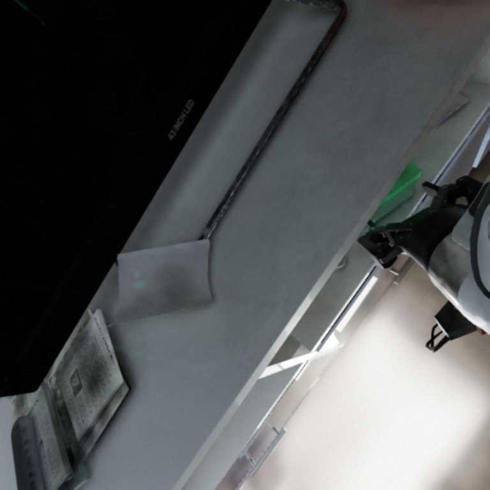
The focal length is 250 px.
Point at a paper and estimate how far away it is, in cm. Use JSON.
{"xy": [180, 288], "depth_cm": 34.5}
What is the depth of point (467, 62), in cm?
24.0
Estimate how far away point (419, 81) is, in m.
0.259
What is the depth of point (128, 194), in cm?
34.8
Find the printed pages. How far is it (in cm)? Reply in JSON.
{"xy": [89, 372], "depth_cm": 38.0}
